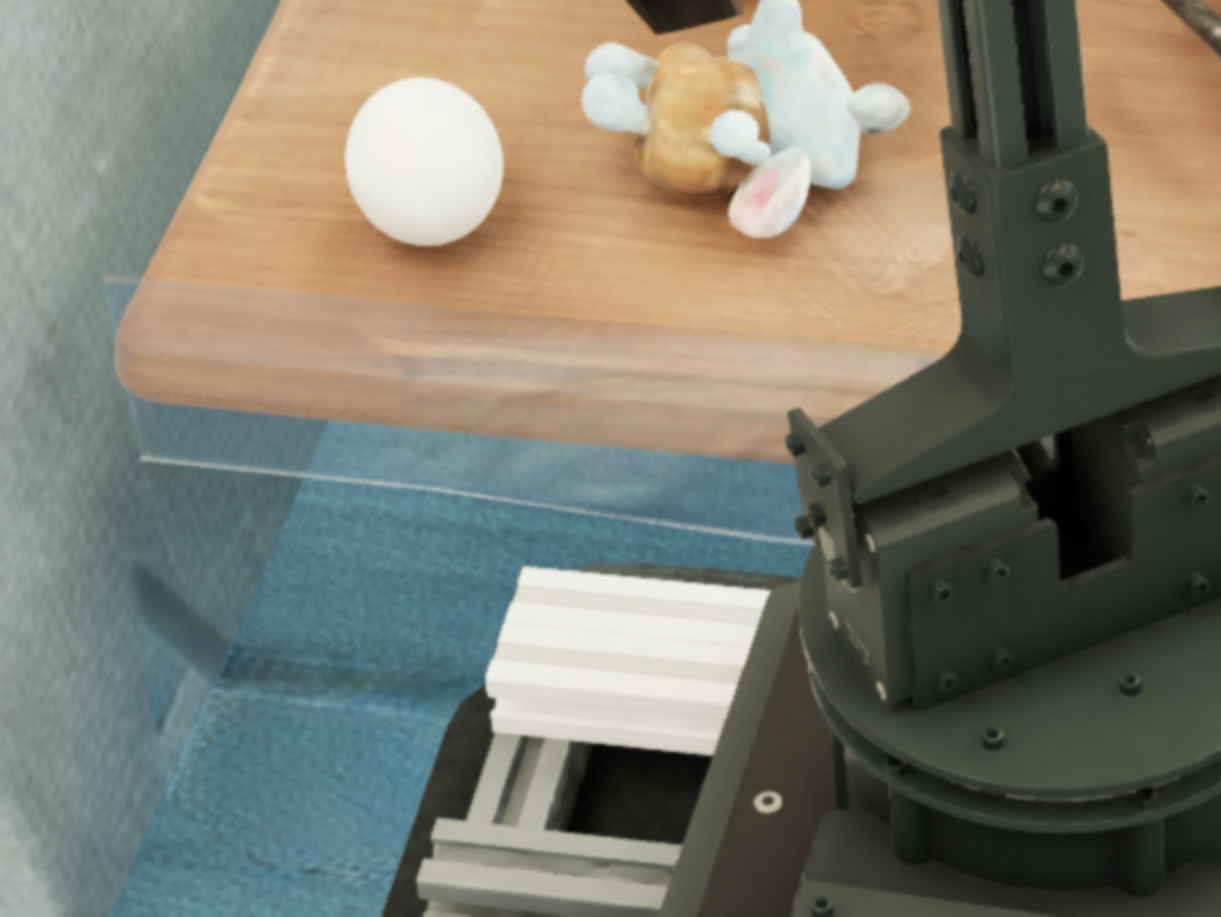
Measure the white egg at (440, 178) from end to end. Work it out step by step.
True size ≈ 4.6 cm
Edges: (364, 103), (483, 221)
Size in pixels = sqrt((483 - 364)^2 + (221 - 103)^2) = 168 px
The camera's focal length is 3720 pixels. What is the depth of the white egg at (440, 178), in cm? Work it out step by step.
Distance = focal length * true size / size in pixels = 3720 * 4.6 / 168 = 101.9 cm
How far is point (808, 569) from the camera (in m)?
0.765
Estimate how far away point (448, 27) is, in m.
1.097
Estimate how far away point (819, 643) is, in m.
0.748
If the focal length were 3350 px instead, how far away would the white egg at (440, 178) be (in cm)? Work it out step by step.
Distance = focal length * true size / size in pixels = 3350 * 4.6 / 168 = 91.7 cm
